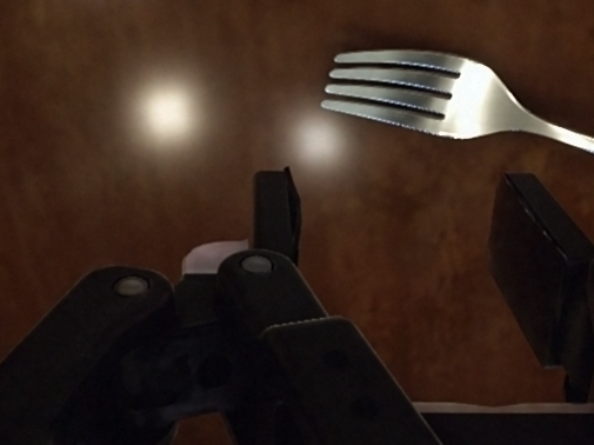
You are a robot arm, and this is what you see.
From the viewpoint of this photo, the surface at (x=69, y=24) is 23.8 centimetres away.
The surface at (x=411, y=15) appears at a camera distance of 24.5 centimetres.
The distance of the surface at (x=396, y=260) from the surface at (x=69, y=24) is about 12.8 centimetres.
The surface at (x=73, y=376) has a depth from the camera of 10.0 centimetres.
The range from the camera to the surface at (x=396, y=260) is 28.2 centimetres.
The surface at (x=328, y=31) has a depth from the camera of 24.5 centimetres.
